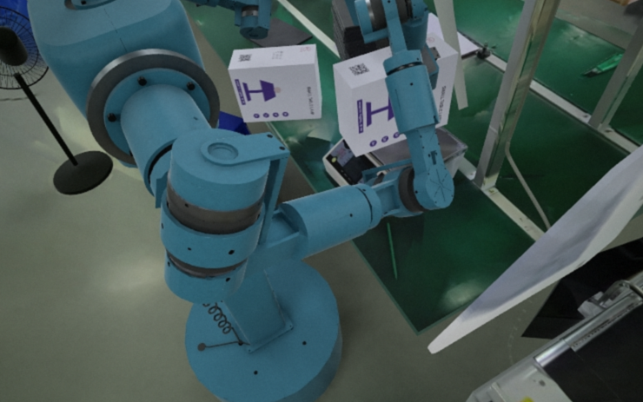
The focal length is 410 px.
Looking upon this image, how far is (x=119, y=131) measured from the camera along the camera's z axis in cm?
54.7

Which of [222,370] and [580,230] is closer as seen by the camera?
[580,230]

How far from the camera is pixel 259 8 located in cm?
103.5

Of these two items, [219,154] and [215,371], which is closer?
[219,154]

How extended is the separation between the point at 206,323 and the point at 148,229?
0.870 metres

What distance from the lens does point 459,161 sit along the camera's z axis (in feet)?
3.754

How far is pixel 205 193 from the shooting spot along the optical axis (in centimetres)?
36.8

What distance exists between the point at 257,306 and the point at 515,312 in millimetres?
1093

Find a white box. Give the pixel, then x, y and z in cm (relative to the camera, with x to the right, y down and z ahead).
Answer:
(275,71), at (-14.3, -40.3, 128.9)

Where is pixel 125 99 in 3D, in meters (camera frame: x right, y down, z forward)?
(-0.249, -0.129, 0.523)

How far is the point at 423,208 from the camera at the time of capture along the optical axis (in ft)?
2.267

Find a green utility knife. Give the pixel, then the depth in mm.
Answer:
(612, 60), 1457 mm

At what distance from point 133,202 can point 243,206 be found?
2129 mm

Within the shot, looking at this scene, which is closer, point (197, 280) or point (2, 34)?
point (197, 280)

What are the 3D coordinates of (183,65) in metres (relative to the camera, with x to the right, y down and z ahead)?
(-0.181, -0.178, 0.543)

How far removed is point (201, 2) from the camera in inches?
39.21

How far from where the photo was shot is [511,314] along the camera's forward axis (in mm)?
1696

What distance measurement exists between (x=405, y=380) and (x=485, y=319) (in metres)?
1.285

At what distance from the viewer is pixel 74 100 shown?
561mm
